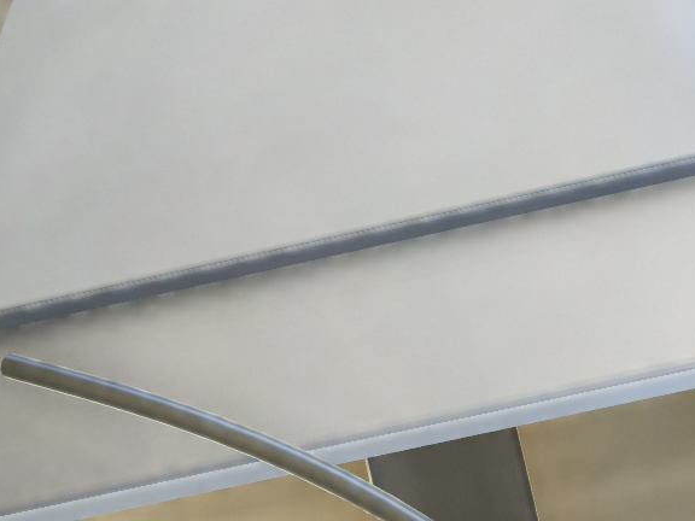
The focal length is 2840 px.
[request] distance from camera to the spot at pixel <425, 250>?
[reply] 536 mm
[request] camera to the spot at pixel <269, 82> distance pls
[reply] 530 mm
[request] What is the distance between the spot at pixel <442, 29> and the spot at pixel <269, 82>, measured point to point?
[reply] 34 mm
